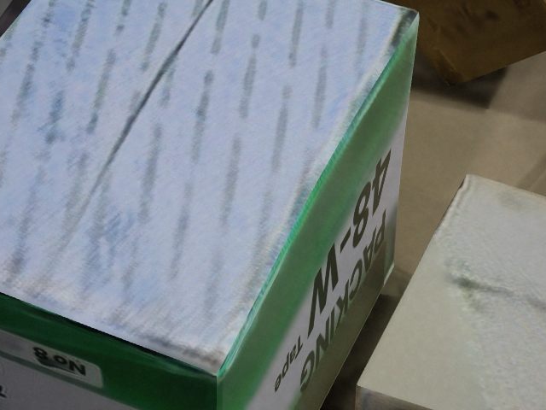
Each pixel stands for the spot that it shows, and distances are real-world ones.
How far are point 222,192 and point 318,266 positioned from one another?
0.407 feet

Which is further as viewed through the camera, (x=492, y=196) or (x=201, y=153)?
(x=492, y=196)

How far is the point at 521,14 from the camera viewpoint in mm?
1791

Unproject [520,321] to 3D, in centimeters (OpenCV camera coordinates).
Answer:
(18.8, 8.8, 149.1)

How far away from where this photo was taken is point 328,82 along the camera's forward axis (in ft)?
4.806

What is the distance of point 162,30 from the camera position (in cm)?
149.5

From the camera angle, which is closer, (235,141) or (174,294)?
(174,294)

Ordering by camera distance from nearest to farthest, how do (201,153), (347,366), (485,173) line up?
(201,153)
(347,366)
(485,173)

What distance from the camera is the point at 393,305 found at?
1.711 metres

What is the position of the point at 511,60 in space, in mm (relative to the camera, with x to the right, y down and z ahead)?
(223, -135, 1837)

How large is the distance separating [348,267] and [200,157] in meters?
0.215

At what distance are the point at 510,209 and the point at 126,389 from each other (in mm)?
396

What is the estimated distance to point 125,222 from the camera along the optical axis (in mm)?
1362

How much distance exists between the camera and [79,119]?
4.683ft

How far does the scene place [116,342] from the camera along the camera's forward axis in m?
1.298

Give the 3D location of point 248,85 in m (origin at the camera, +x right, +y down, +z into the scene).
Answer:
(-0.018, -0.088, 1.458)

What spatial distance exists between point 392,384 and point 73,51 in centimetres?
34.5

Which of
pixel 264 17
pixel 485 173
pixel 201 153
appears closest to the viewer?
pixel 201 153

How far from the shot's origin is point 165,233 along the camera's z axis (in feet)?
4.449

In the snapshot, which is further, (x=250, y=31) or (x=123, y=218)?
(x=250, y=31)

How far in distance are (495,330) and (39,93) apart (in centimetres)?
38.5

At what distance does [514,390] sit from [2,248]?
15.40 inches

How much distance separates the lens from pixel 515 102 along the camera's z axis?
188.0cm
